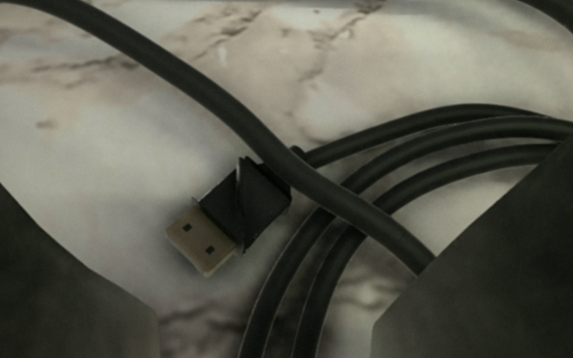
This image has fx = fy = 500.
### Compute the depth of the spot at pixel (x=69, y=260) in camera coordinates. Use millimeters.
approximately 56 mm

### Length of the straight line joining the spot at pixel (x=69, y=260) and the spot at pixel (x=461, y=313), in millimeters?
approximately 44 mm

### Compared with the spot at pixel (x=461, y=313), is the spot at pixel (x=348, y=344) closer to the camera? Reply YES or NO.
NO

